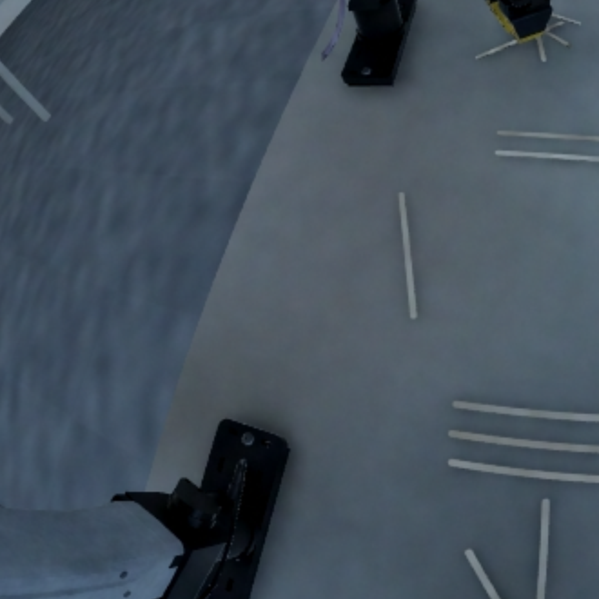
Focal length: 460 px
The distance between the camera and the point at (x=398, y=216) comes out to 463mm.
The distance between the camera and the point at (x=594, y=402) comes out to 331mm.
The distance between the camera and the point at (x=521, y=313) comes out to 382mm.
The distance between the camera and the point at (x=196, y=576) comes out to 274mm.
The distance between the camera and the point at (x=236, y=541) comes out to 356mm.
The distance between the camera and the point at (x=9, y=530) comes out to 173mm.
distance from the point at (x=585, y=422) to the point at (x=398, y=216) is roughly 273mm
